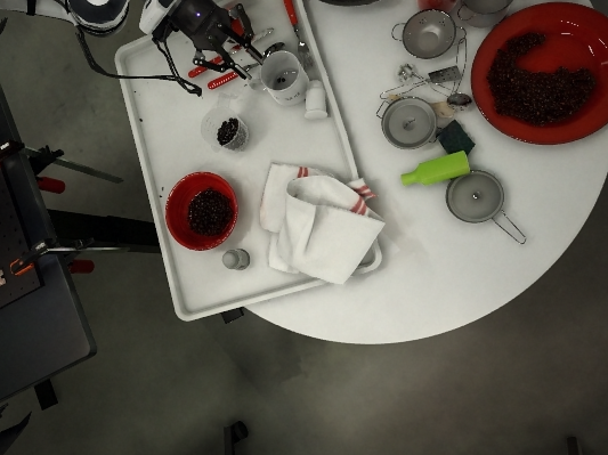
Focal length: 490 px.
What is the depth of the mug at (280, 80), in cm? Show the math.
Real size ≈ 8.4 cm
Edge pixels: (272, 95), (294, 56)
Apparent size = √((294 - 272)² + (95 - 56)²) = 45 px
Distance = focal length × real size / apparent size = 490 × 8.4 / 45 = 91.5 cm
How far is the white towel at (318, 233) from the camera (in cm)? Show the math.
Real size ≈ 20.2 cm
Edge pixels: (310, 275), (330, 173)
Apparent size = √((330 - 310)² + (275 - 173)²) = 104 px
Distance = focal length × real size / apparent size = 490 × 20.2 / 104 = 95.2 cm
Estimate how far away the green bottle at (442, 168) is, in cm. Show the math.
Real size ≈ 12.0 cm
Edge pixels: (401, 180), (467, 161)
Apparent size = √((467 - 401)² + (180 - 161)²) = 69 px
Distance = focal length × real size / apparent size = 490 × 12.0 / 69 = 85.2 cm
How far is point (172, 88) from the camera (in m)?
1.11
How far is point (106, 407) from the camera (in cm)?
192.7
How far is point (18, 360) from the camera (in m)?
0.87
